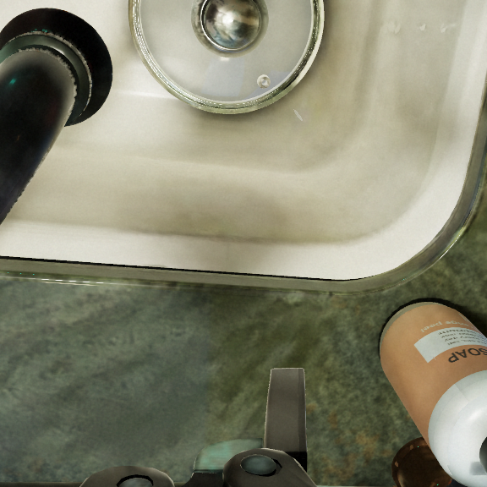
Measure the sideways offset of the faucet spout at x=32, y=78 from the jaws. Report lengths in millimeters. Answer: Left: 93mm
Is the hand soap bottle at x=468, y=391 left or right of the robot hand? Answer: Right
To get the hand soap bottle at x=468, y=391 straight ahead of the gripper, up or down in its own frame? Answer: Down
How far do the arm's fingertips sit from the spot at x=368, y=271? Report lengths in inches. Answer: 13.7in
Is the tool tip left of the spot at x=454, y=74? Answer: Yes
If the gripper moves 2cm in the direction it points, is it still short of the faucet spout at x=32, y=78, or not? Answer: Yes
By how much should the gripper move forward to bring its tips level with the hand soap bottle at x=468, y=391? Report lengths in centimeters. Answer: 21.0cm
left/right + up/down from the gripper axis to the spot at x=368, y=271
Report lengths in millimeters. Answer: Right: 25mm and down: 67mm
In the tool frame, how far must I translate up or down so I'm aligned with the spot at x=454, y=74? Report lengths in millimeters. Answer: Up: 61mm
